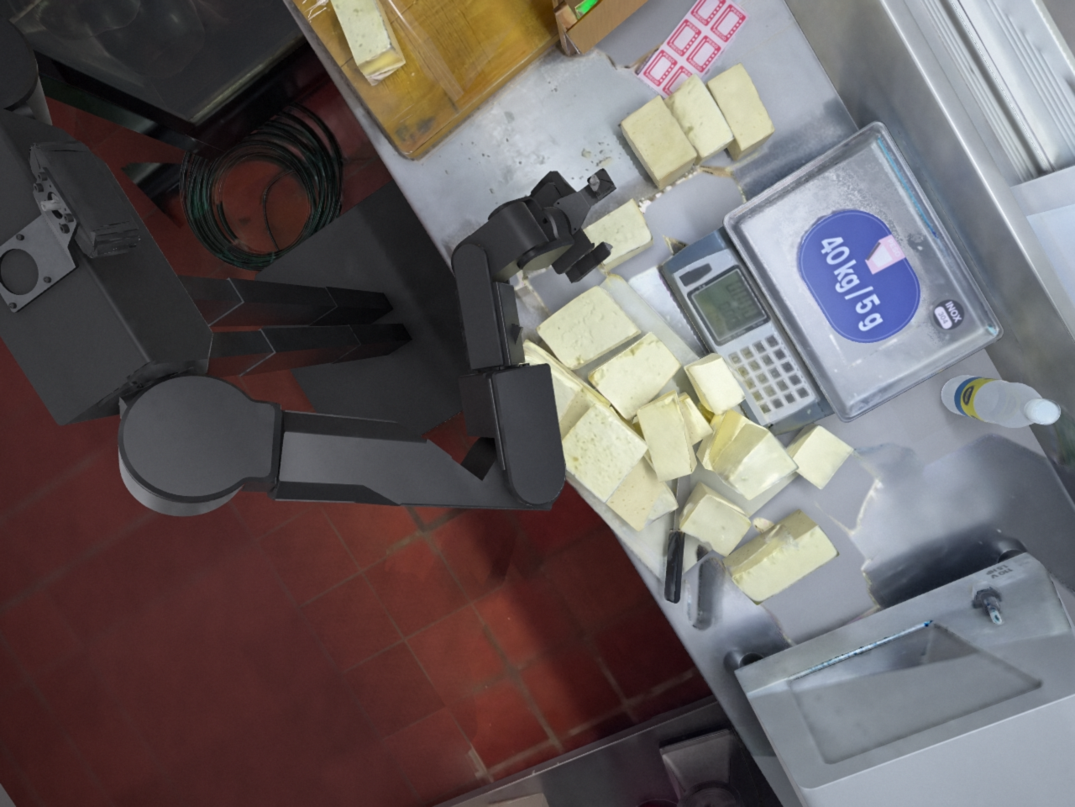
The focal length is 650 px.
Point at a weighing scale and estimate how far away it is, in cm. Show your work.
Pixel: (833, 237)
Opposite edges: (800, 168), (925, 380)
Span in the image = sqrt((925 - 800)**2 + (380 - 168)**2) = 246 px
Real span ~ 34.5 cm
Depth = focal length * real span / span in the image = 650 * 34.5 / 246 = 91.2 cm
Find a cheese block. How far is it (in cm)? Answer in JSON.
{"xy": [694, 419], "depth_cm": 98.8}
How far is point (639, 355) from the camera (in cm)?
99.5
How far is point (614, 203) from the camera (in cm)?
104.3
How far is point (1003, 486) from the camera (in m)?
1.024
